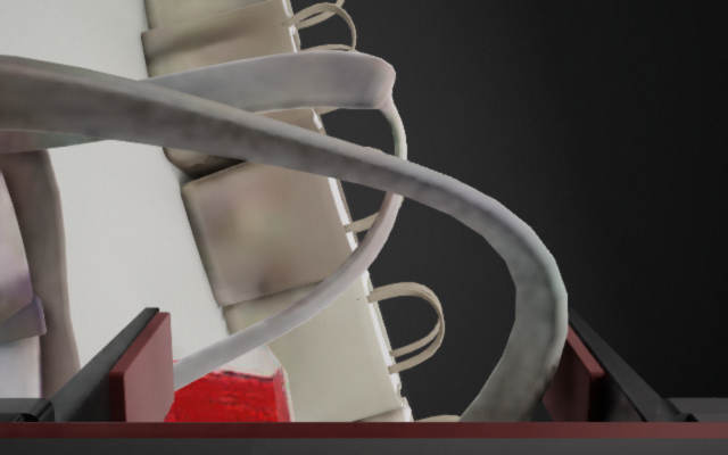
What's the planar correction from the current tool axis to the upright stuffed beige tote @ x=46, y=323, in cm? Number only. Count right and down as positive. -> -13.6, 4.1
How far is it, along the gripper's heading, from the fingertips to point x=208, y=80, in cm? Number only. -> 11.1
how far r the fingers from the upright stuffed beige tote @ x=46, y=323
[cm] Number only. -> 20.6
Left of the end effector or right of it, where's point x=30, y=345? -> left
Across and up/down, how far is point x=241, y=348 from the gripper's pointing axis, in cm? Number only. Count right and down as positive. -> -5.6, 6.2
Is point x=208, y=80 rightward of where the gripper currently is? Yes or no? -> no
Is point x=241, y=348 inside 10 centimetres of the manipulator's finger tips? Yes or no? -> no
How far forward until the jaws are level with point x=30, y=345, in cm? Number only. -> 14.8
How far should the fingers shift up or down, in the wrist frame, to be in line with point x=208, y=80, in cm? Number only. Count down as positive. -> -6.4
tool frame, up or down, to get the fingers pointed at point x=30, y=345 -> down
